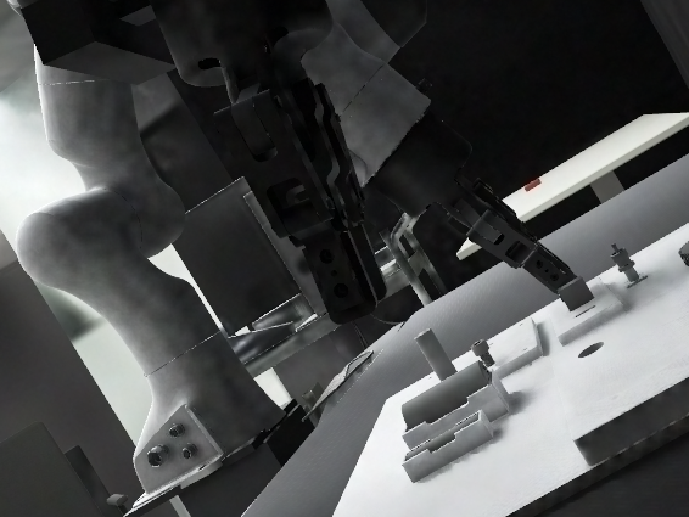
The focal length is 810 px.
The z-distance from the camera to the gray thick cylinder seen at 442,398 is 507 mm.
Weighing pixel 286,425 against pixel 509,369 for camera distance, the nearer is pixel 509,369.
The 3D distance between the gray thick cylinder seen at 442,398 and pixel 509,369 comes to 88 mm.
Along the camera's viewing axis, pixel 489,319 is 867 mm out.
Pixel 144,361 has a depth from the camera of 1056 mm.
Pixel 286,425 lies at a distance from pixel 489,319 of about 346 mm.
